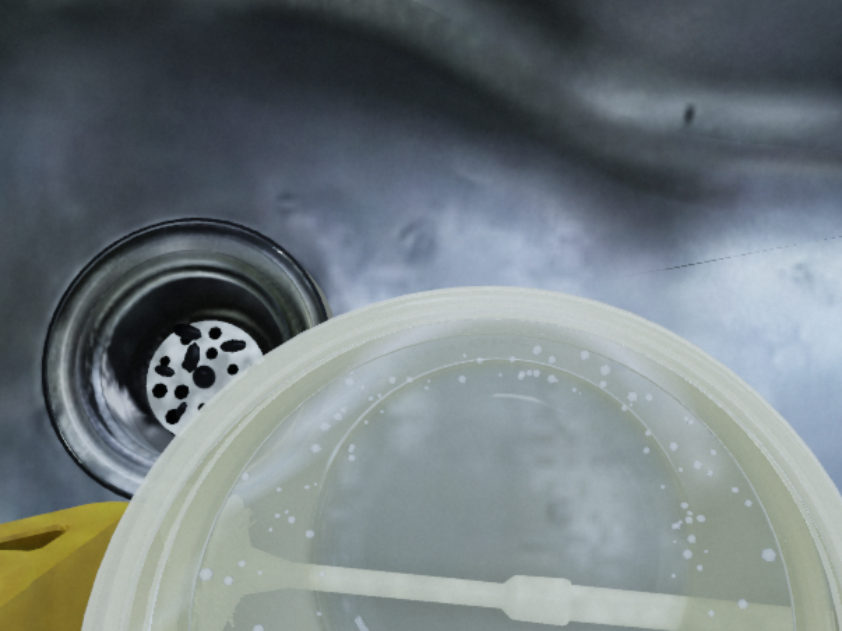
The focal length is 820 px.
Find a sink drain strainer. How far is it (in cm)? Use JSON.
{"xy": [191, 303], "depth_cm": 35.1}
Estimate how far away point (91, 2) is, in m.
0.331
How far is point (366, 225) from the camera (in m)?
0.328
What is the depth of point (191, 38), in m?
0.334
